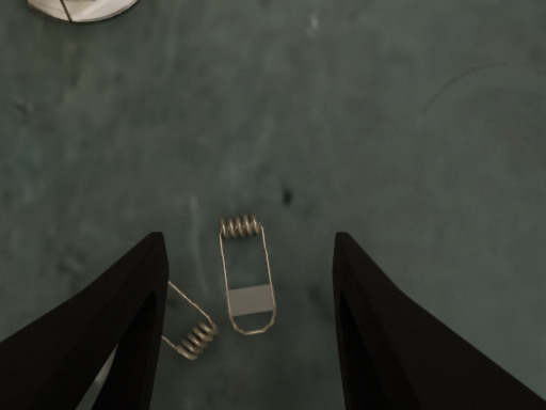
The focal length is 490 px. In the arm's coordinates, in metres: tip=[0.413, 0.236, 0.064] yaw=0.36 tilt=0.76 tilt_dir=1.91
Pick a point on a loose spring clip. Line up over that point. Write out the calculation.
Loose spring clip: at (245, 306)
Where the gripper would land: (253, 249)
Gap right in the image ≈ -0.003 m
Gap up in the image ≈ -0.019 m
Image right, in the arm's axes = (cos(yaw), sin(yaw)) = (cos(0.36), sin(0.36)) = (0.936, 0.352)
Image up, in the arm's axes = (-sin(yaw), cos(yaw)) = (-0.352, 0.936)
Move = gap right * image right + gap up * image up = -0.003 * (0.936, 0.352) + (-0.019) * (-0.352, 0.936) = (0.004, -0.019) m
New position = tip + move = (0.413, 0.236) + (0.004, -0.019) = (0.417, 0.217) m
Distance to move = sqrt(0.004^2 + (-0.019)^2) = 0.019 m
Lined up already (within 0.02 m)? 0.019 < 0.02, so yes
